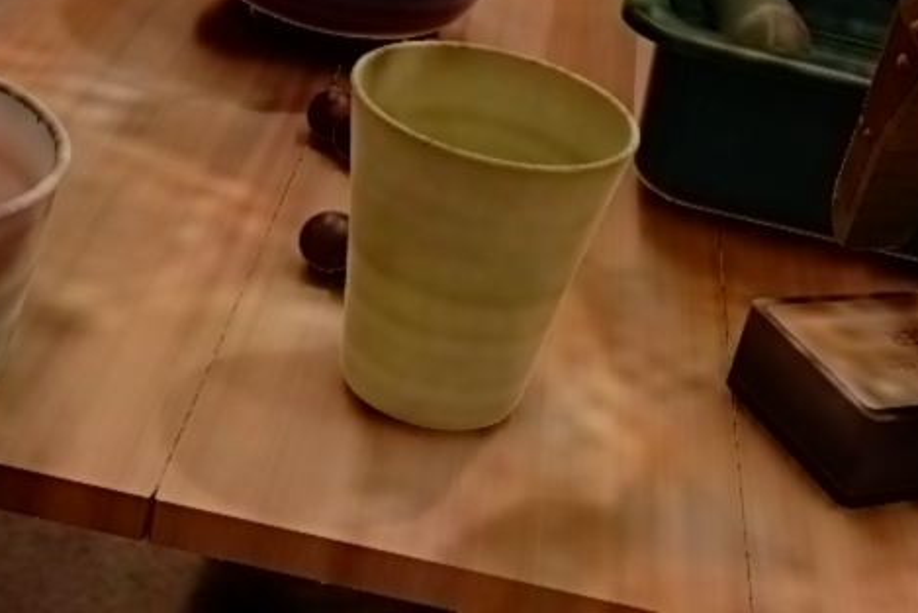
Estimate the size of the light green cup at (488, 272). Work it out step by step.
Physical span ≈ 10.5 cm
Endpoints: (483, 426), (497, 49)
Span in the image = √((497 − 483)² + (426 − 49)²) = 377 px
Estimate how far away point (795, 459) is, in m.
0.507
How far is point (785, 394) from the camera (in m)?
0.509
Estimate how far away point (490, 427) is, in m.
0.488
